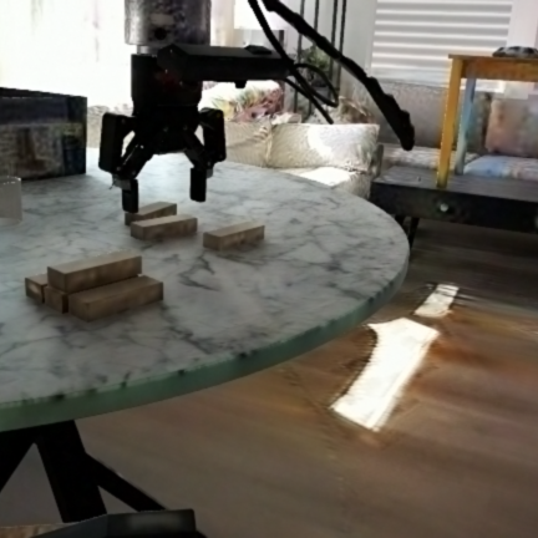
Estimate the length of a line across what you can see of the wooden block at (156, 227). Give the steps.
True size ≈ 7.9 cm
Edges: (130, 232), (197, 221)
Size in pixels = sqrt((197 - 130)^2 + (232 - 221)^2) = 68 px
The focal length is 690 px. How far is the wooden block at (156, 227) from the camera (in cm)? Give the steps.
Depth = focal length * true size / size in pixels = 690 * 7.9 / 68 = 80.2 cm
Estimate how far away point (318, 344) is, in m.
0.537
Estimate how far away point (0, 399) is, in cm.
40.3
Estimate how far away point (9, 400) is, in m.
0.402
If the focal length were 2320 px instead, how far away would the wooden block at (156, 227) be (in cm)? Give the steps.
Depth = focal length * true size / size in pixels = 2320 * 7.9 / 68 = 269.5 cm
